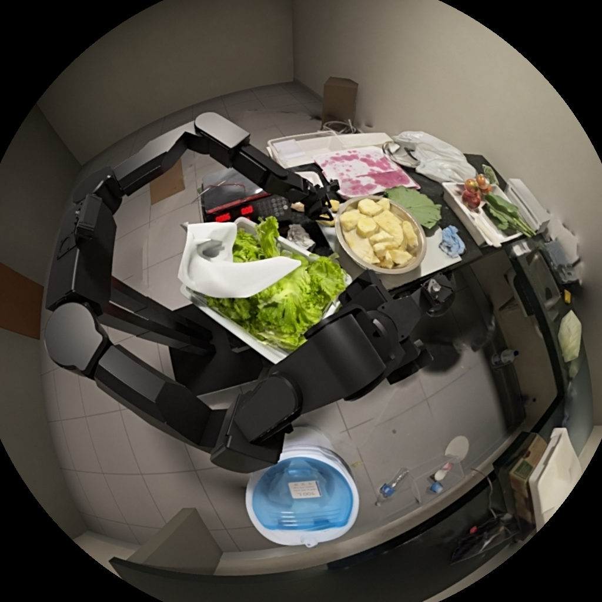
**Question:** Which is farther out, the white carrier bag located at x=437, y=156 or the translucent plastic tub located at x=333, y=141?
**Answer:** The translucent plastic tub.

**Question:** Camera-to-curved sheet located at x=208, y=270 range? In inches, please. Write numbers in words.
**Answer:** Twenty inches.

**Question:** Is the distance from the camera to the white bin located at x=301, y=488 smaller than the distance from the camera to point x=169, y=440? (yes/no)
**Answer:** Yes.

